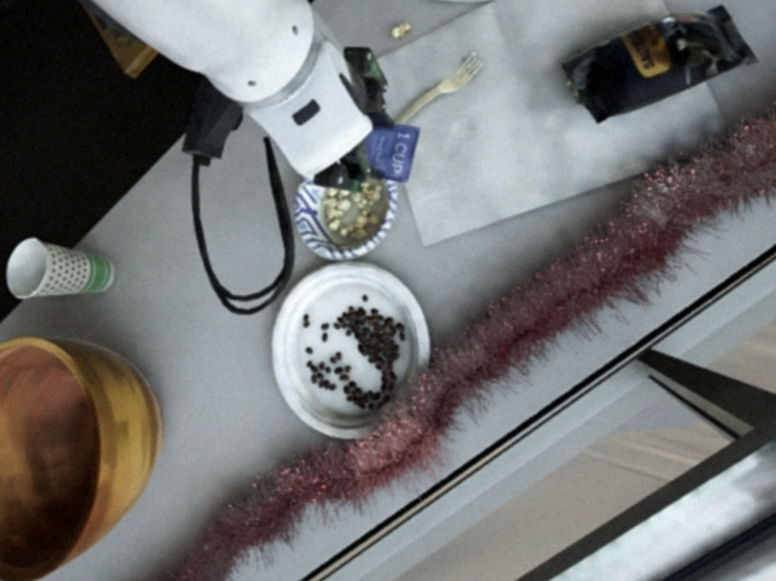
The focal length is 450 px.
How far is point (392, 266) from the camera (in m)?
0.594
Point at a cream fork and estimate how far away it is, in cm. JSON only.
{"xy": [448, 82], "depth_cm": 59.4}
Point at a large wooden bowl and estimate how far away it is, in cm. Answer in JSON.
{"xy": [21, 453], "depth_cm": 68.4}
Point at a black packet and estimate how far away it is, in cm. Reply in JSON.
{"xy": [669, 59], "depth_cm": 44.7}
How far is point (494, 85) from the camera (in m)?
0.573
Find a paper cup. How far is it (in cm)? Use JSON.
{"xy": [85, 270], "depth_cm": 70.8}
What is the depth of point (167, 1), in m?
0.220
